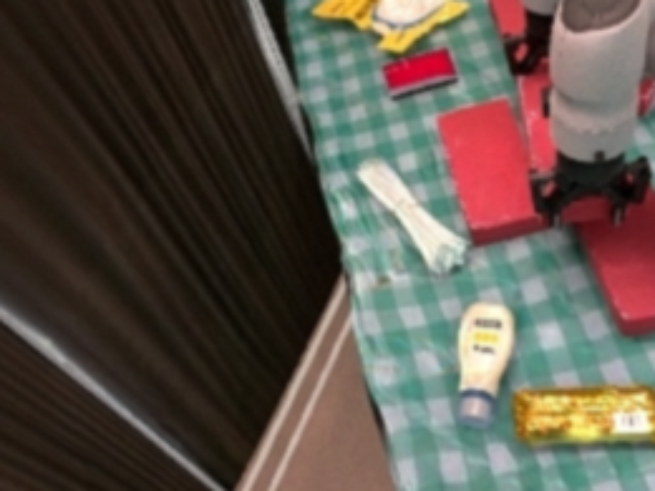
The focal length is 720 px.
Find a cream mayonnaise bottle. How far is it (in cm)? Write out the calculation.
Position in the image: (495, 338)
Edge pixels: (486, 302), (486, 392)
Size in the image = 392 − 302 = 90 px
Physical size ≈ 11.7 cm
Distance = focal length × physical size ÷ size in the image = 720 × 11.7 ÷ 90 = 93.6 cm
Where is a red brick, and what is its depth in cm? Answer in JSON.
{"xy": [495, 207], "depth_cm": 100.9}
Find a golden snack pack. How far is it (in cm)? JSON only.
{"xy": [623, 414], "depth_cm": 80.1}
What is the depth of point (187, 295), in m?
1.14
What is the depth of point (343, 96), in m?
1.28
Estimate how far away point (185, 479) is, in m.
1.11
